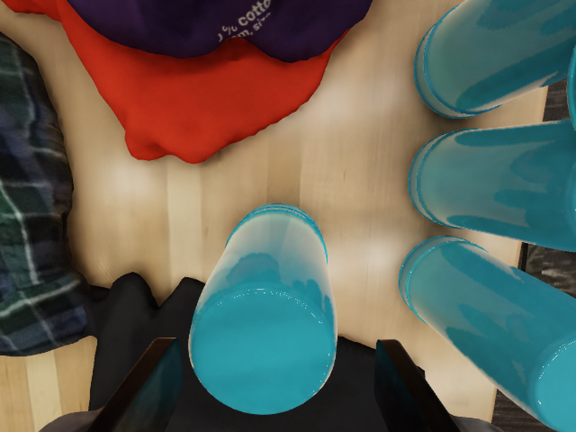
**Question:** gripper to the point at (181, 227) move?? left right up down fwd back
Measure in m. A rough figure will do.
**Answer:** 0.08 m to the left, 0.02 m up, 0.13 m forward.

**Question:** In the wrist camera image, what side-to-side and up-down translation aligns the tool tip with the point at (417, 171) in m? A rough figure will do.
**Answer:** 0.10 m to the right, 0.06 m up.

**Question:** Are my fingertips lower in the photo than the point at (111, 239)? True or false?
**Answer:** True.

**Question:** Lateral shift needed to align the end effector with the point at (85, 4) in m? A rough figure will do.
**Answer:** 0.10 m to the left.

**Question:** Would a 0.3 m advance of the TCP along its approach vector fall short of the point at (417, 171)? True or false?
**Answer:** False.

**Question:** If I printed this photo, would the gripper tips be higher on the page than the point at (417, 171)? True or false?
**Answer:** False.

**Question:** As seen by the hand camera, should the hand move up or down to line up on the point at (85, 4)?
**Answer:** Up.

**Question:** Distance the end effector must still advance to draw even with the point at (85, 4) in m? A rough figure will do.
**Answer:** 0.07 m.

